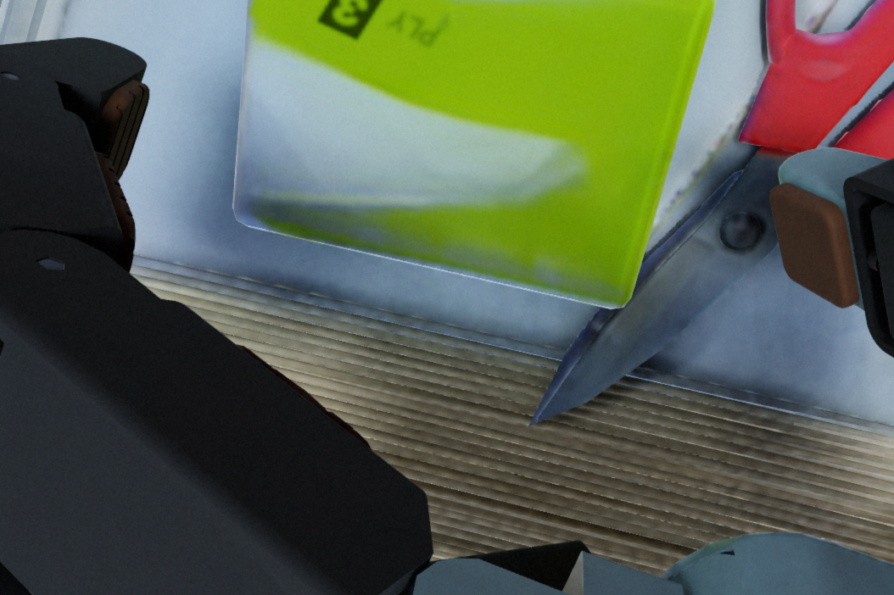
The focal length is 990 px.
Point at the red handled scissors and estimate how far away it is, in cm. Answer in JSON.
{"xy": [782, 118], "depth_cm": 24.8}
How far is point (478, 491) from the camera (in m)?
0.308
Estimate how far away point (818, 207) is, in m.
0.157
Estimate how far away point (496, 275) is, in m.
0.226
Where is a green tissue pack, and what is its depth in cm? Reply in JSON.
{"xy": [502, 97], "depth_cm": 20.7}
